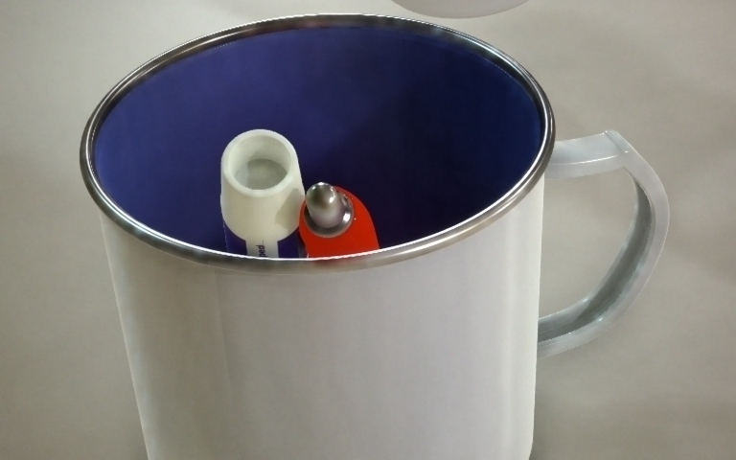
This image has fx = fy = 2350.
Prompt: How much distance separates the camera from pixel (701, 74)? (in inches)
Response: That's 26.2 inches.

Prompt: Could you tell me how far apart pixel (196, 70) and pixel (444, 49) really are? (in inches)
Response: The distance is about 2.2 inches.

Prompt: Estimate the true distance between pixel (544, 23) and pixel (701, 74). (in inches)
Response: About 2.1 inches, straight-line.

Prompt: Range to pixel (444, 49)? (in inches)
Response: 20.4 inches or so.

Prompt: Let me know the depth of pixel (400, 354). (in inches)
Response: Roughly 18.3 inches.

